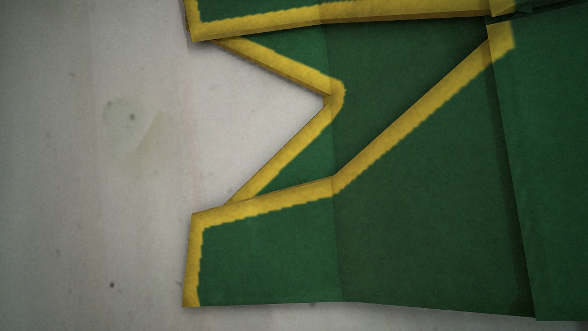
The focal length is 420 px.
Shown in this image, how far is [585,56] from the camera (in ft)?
0.353

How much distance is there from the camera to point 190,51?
20.8 cm

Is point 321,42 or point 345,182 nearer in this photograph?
point 345,182

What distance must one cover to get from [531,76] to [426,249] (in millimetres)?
58

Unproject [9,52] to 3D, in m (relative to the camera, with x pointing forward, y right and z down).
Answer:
(0.253, -0.173, -0.069)

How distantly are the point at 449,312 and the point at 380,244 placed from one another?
0.124ft

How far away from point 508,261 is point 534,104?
43 millimetres

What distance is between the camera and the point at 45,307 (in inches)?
8.37

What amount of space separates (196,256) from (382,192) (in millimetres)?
85

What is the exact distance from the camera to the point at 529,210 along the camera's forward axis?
0.108m

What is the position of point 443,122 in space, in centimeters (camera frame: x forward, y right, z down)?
(12.9, 4.6, -1.3)

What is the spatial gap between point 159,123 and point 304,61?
80 mm

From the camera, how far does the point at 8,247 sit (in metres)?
0.228

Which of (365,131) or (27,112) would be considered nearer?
(365,131)

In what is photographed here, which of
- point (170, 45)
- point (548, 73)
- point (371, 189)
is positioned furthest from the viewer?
point (170, 45)

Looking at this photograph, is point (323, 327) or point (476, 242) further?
point (323, 327)

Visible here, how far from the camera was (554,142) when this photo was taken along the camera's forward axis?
0.107m

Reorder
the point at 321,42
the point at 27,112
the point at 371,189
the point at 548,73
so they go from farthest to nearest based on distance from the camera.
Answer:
the point at 27,112, the point at 321,42, the point at 371,189, the point at 548,73

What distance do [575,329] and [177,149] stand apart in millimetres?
174

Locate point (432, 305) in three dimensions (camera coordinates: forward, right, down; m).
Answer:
(0.130, 0.043, 0.044)

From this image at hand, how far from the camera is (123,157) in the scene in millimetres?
211

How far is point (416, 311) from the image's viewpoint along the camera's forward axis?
155 mm

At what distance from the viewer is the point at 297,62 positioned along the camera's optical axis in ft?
0.594
